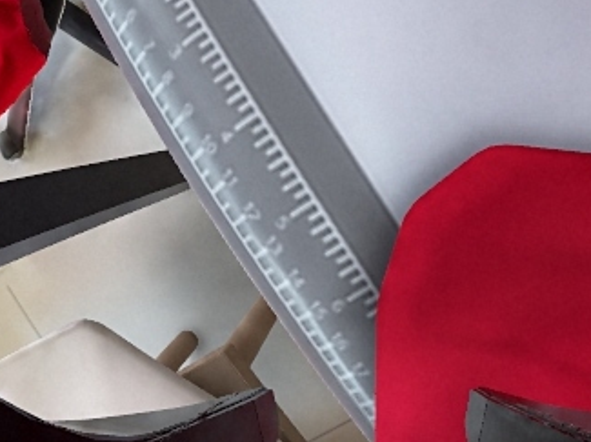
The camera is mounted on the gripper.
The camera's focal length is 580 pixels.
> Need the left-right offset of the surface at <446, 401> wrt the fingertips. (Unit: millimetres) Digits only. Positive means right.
+19
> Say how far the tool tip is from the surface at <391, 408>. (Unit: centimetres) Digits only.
3.3
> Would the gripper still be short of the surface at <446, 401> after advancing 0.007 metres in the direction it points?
yep
